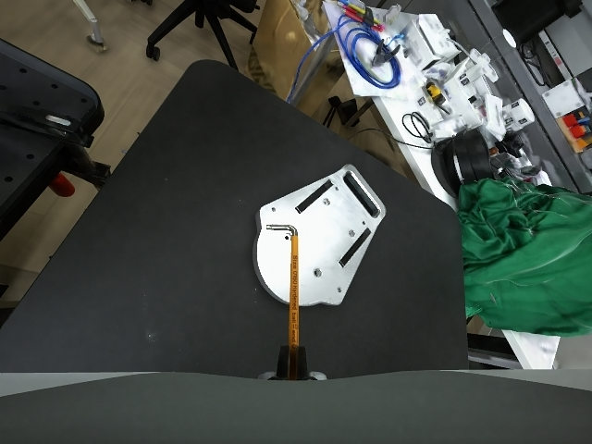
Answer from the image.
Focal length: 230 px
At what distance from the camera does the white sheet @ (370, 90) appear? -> 64 centimetres.
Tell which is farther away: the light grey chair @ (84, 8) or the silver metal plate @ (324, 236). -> The light grey chair.
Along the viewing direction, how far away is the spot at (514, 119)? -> 88 centimetres.
